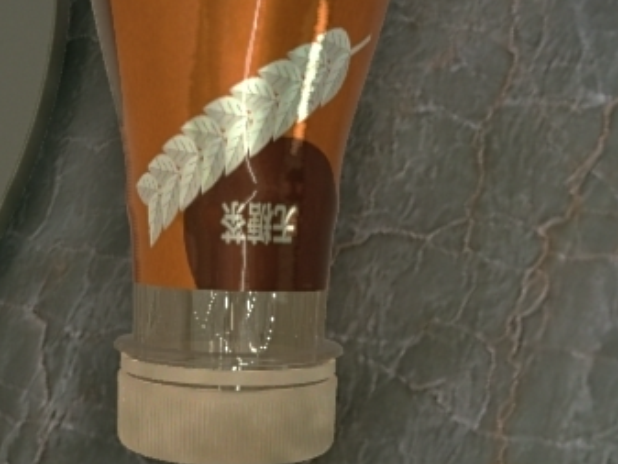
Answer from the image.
nearer to lens (point column 474, row 87 / point column 222, row 127):
point column 222, row 127
camera depth of point column 459, row 345:
17 cm
the brown plastic bottle at pixel column 242, row 112 z-depth:
14 cm
camera-to-point column 334, row 2 distance:
14 cm
measured distance the brown plastic bottle at pixel column 242, row 112 to point column 334, row 2:
2 cm
point column 406, row 254 range from camera:
17 cm
viewer distance to point column 453, row 312:
17 cm
